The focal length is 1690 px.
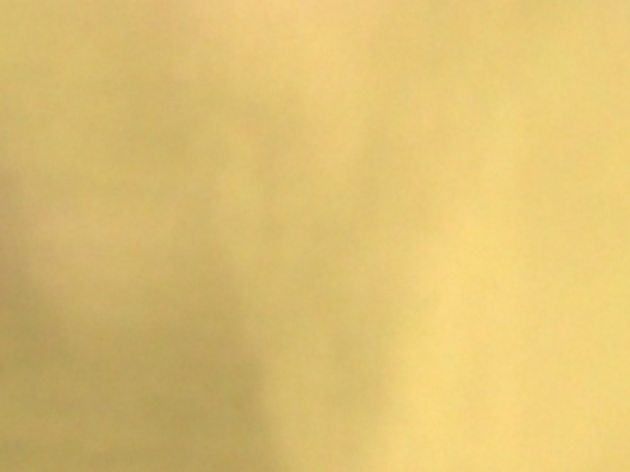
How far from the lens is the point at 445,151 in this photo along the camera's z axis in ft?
0.348

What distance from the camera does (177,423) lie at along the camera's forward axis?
0.114m

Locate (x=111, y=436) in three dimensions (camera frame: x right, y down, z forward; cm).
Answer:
(-1.4, 1.4, 11.4)

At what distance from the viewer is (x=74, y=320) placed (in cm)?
11.1

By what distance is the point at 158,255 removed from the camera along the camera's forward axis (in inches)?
4.28

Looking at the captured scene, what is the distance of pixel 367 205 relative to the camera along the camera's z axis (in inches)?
4.23

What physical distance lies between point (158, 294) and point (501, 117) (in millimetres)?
25

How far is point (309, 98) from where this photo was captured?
10.4 centimetres

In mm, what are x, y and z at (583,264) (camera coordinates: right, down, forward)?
(17, 2, 110)

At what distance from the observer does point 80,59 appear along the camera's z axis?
0.103m

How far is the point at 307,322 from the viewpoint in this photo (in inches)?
4.37

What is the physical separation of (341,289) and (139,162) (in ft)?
0.052

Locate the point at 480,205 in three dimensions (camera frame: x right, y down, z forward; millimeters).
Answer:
(10, -2, 108)

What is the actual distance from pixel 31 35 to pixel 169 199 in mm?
14

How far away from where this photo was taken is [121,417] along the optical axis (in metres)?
0.114

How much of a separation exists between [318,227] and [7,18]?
0.077 ft
